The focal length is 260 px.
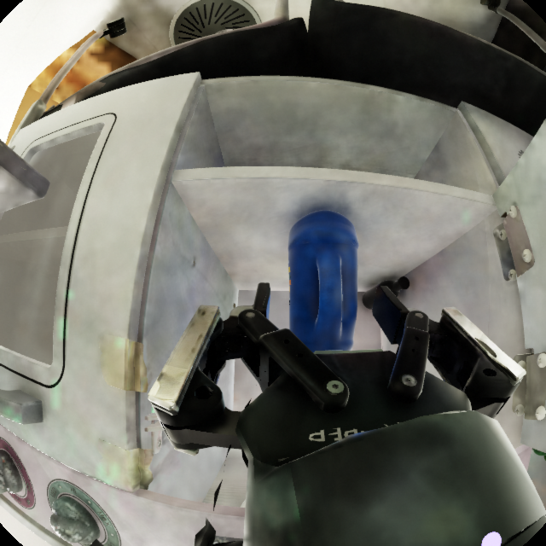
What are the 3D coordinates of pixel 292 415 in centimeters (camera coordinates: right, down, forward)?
(0.6, 4.2, 6.7)

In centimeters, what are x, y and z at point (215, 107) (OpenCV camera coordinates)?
(-5.3, -15.3, 19.7)

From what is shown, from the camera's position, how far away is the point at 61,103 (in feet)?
0.727

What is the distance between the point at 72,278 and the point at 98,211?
4.2 centimetres

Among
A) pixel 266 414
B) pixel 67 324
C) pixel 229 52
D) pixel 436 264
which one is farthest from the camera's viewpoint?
pixel 436 264

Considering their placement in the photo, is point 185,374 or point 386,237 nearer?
point 185,374

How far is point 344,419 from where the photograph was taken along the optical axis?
0.212 feet

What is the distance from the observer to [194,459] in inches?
6.53

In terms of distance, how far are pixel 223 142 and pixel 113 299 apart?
0.203 meters

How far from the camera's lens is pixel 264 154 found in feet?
0.853

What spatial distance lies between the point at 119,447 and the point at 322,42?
1.190ft

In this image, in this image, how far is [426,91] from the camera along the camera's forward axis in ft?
0.644

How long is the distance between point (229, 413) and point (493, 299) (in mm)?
204

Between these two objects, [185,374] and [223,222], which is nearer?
[185,374]

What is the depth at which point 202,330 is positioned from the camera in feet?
0.319

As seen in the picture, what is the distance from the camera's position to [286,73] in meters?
0.221

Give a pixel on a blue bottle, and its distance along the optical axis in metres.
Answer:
(323, 257), 0.145 metres

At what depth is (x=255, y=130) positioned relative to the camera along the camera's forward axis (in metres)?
0.226
